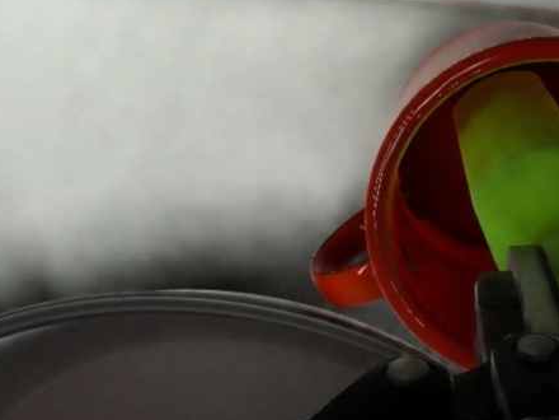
depth reading for point column 142, row 271: 12 inches.
camera depth of point column 459, row 267: 11 inches.
measured depth of point column 112, row 253: 12 inches.
distance from camera to point column 55, row 29: 11 inches.
point column 226, row 223 camera distance: 12 inches.
camera-to-point column 319, row 136 distance: 11 inches.
point column 334, row 183 camera depth: 11 inches.
